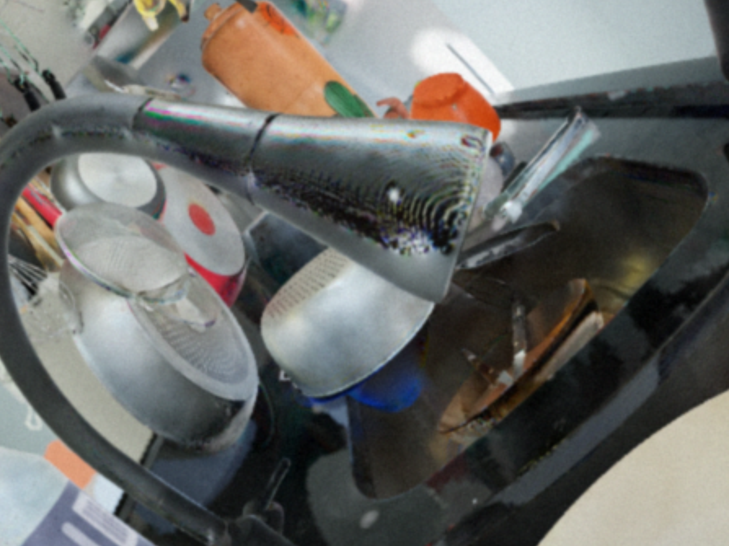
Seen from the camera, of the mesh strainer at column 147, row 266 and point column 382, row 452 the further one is point column 382, row 452.
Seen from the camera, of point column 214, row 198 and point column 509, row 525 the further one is point column 214, row 198.
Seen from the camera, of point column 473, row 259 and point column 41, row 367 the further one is point column 473, row 259.
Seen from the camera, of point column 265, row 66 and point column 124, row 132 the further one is point column 265, row 66.
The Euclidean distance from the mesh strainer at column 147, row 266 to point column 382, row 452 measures 27.6 cm.
